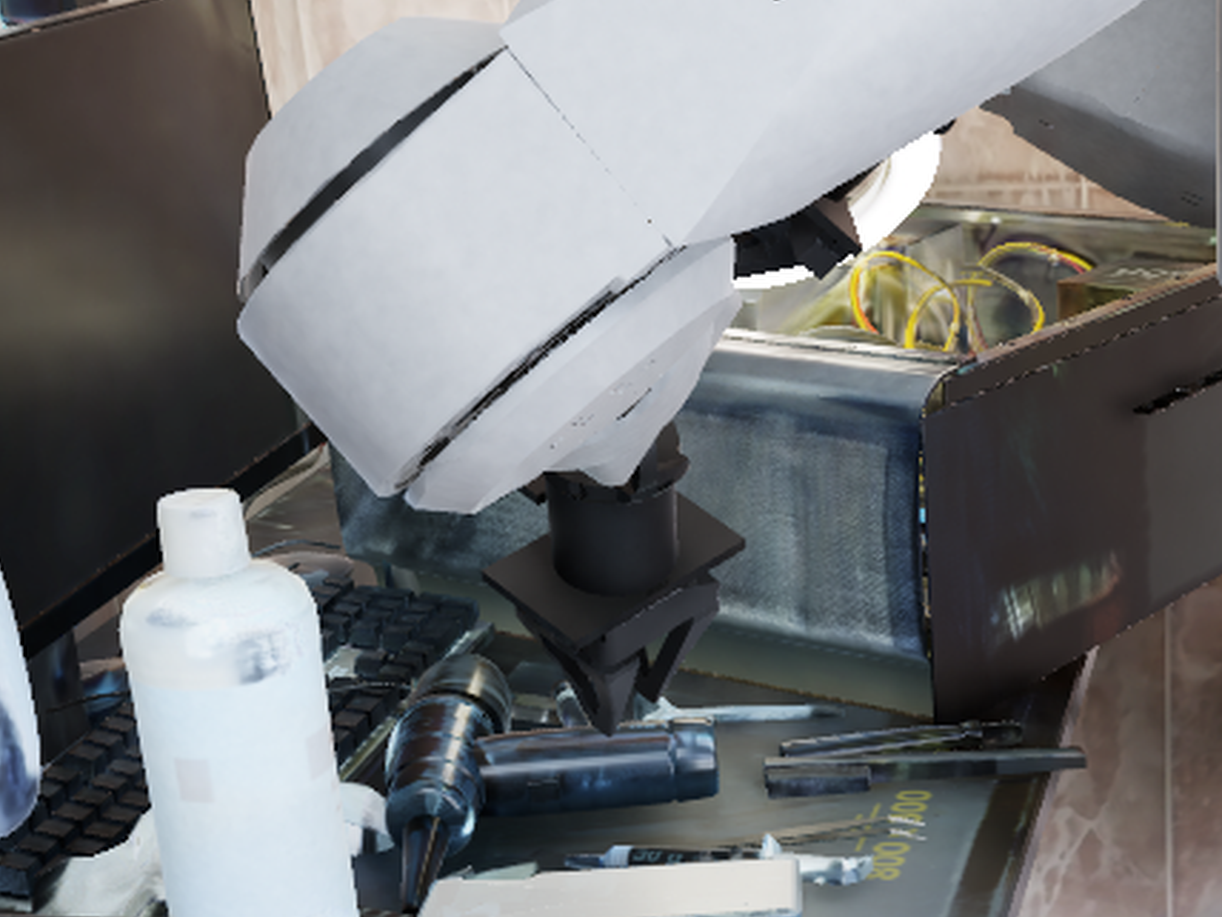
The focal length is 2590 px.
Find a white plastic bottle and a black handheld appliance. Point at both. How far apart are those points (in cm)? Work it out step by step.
White plastic bottle: at (246, 872), depth: about 94.1 cm
Black handheld appliance: at (466, 764), depth: about 125.6 cm
Gap across the image: about 5.0 cm
Depth gap = 125.6 - 94.1 = 31.5 cm
Straight-line distance = sqrt(gap across the image^2 + depth gap^2) = sqrt(5.0^2 + 31.5^2) = 31.9 cm
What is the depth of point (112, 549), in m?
1.334
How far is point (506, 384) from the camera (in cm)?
65.1
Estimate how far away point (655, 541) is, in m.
1.149
